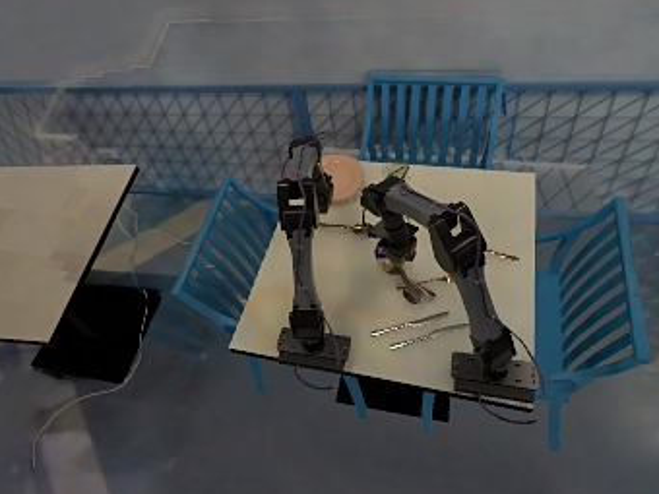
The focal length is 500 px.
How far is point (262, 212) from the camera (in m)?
1.909
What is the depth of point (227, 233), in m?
1.770
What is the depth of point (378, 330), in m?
1.386
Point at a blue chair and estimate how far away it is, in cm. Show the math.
Position in the image: (456, 163)
Endpoints: (366, 115), (498, 124)
Size in the image = √((498 - 366)² + (124 - 115)²) = 132 px
Physical size ≈ 50.6 cm
Depth = focal length × physical size / size in the image = 500 × 50.6 / 132 = 191.7 cm
